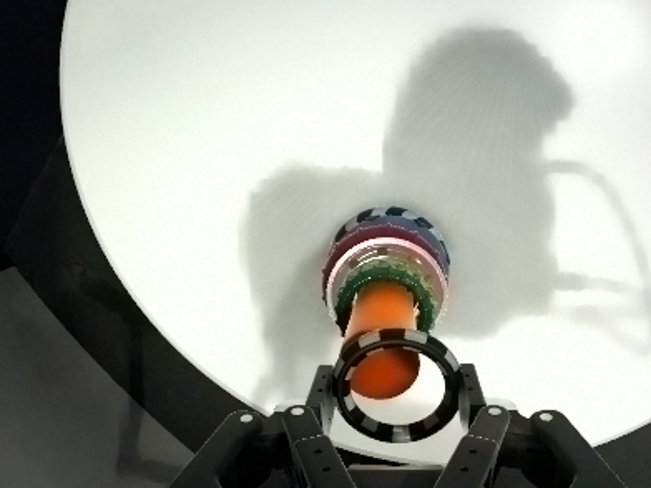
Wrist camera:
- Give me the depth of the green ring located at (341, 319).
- roughly 10.9in
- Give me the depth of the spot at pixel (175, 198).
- roughly 16.2in
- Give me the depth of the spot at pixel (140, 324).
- roughly 67.7in
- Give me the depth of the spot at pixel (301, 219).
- roughly 15.6in
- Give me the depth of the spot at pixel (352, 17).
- roughly 13.7in
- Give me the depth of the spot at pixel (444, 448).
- roughly 16.8in
